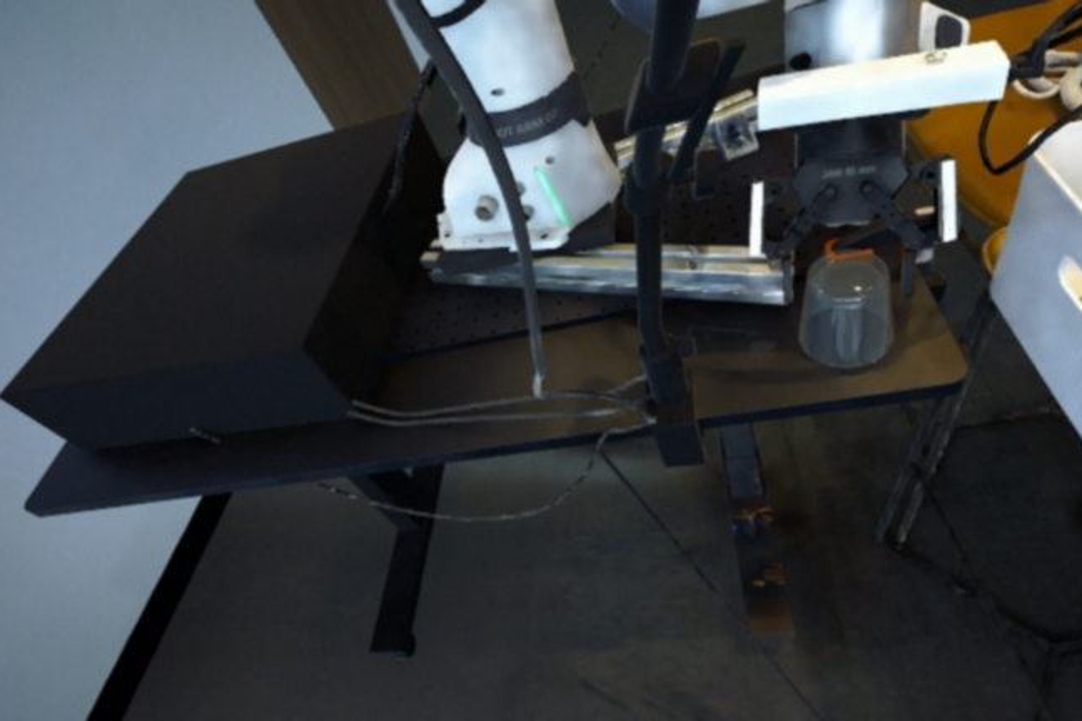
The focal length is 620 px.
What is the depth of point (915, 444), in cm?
90.8
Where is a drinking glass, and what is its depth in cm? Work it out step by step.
Pixel: (840, 292)
Endpoints: (845, 250), (845, 368)
Apparent span = 368 - 250 = 118 px
Physical span ≈ 10.1 cm
Depth = focal length × physical span / apparent span = 620 × 10.1 / 118 = 53.1 cm
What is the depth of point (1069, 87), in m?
0.723
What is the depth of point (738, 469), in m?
1.095
